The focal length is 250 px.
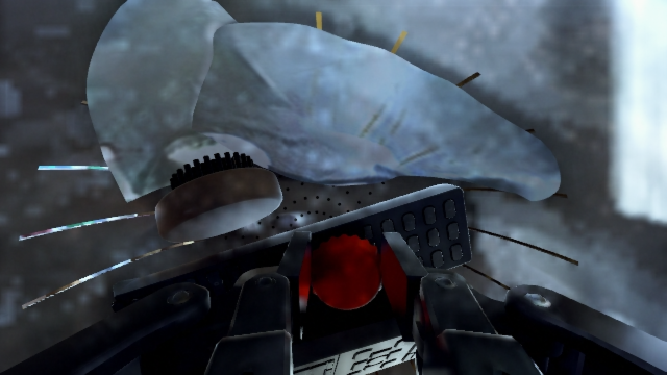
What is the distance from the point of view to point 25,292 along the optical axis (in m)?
0.094

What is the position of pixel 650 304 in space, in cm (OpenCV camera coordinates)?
(9.5, 3.5, 7.5)

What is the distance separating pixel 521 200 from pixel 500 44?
71mm

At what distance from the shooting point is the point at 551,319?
5.2 cm

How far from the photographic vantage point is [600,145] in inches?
2.75

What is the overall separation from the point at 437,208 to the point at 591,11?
0.292ft

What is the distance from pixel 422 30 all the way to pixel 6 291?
16.5 centimetres

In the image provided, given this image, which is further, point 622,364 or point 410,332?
point 410,332

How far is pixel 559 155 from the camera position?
84 mm

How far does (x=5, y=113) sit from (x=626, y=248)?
183 millimetres

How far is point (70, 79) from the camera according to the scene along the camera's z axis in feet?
0.238

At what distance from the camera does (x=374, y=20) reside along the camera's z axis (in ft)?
0.253

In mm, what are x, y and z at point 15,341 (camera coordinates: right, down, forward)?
(-116, 56, 92)

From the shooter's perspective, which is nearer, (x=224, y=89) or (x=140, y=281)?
(x=224, y=89)

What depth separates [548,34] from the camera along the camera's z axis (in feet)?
0.187

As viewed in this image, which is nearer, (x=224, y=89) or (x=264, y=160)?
(x=224, y=89)

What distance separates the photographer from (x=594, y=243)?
0.087 metres
